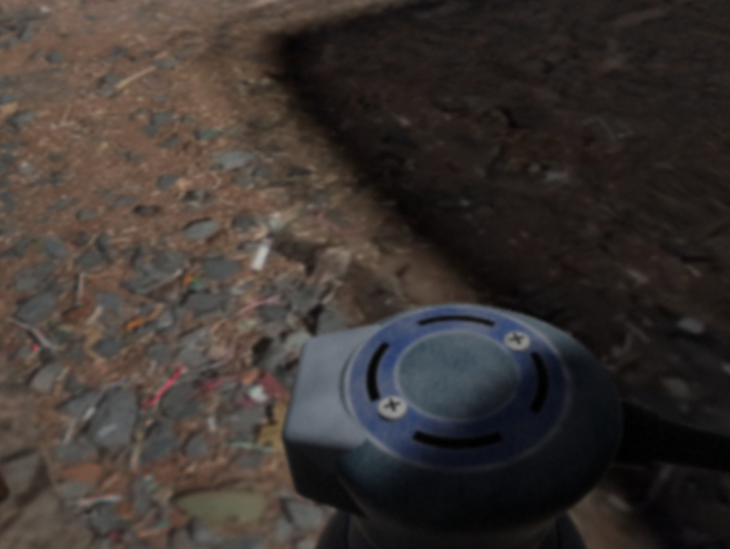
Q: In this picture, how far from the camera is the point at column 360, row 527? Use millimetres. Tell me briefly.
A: It's roughly 227 mm from the lens.
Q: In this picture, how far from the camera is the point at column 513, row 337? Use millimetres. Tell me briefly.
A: It's roughly 217 mm from the lens.
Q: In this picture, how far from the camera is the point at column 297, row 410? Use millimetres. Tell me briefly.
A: It's roughly 210 mm from the lens.
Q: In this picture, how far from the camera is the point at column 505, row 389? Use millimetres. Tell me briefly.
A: It's roughly 205 mm from the lens.
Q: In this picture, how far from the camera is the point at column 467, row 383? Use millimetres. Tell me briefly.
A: It's roughly 207 mm from the lens.
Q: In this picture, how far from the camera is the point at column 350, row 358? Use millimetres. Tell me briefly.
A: It's roughly 220 mm from the lens.
